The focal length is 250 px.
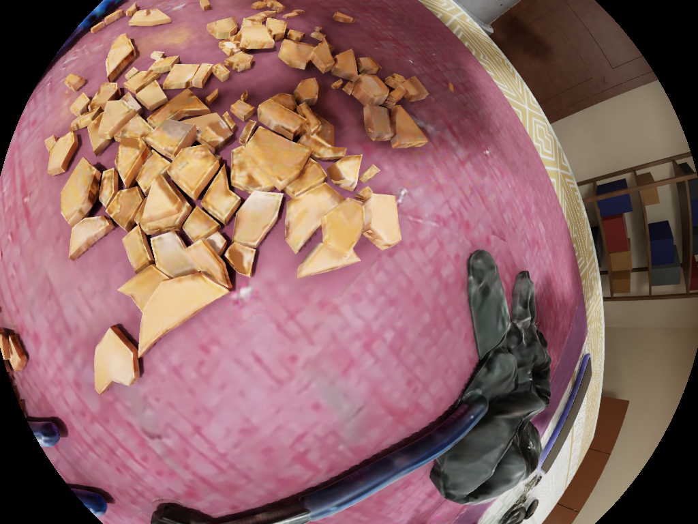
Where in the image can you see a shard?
(410, 134)

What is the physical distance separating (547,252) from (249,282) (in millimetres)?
210

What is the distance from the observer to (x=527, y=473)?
0.075m

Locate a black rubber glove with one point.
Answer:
(476, 477)

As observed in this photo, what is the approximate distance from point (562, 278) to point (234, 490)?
0.917 ft

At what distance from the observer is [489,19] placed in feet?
0.774

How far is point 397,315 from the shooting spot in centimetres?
9.6

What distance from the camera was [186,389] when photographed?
0.063m

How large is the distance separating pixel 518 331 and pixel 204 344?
158 millimetres

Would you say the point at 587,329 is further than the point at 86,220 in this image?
Yes

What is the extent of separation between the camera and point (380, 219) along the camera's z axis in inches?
3.49

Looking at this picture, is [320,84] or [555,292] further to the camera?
[555,292]

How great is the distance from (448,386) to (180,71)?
188 millimetres

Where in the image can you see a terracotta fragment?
(262, 147)

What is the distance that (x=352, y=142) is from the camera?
9.5cm

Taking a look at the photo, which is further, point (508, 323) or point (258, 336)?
point (508, 323)

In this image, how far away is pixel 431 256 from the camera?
0.344 ft

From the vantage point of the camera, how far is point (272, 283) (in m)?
0.079

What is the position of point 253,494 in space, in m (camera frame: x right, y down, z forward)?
(-0.040, 0.096, 0.065)

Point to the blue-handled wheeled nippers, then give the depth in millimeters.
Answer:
[392, 464], 77 millimeters

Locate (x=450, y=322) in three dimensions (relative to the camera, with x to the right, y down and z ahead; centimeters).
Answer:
(4.8, 2.8, 10.7)
